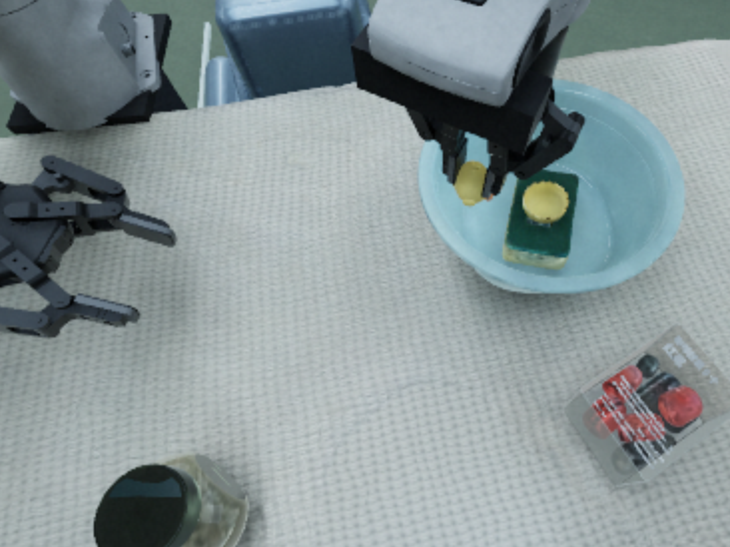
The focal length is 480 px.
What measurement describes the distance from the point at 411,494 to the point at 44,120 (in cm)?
64.4

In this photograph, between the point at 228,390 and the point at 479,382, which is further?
the point at 228,390

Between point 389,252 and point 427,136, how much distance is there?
20.5 centimetres

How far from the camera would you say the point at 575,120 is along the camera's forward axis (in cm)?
29.0

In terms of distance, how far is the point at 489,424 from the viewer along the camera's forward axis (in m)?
0.438

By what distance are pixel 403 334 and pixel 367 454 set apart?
0.120m

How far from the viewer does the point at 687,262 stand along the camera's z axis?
1.551 ft

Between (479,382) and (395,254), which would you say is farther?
(395,254)

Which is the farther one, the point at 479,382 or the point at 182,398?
the point at 182,398

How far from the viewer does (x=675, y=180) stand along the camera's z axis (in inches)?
16.44

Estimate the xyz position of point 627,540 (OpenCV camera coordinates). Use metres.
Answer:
(0.230, 0.229, 0.369)

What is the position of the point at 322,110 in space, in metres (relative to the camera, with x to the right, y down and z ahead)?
(-0.039, -0.211, 0.666)

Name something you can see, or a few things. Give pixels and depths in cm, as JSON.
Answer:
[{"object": "glass jar", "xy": [216, 502], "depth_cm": 38.8}, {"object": "clear plastic box", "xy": [623, 412], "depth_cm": 34.5}]

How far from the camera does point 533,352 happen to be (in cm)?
46.1

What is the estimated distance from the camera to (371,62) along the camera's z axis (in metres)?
0.230

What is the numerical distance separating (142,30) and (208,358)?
20.32 inches

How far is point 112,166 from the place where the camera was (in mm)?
676

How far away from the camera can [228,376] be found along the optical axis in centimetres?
51.2
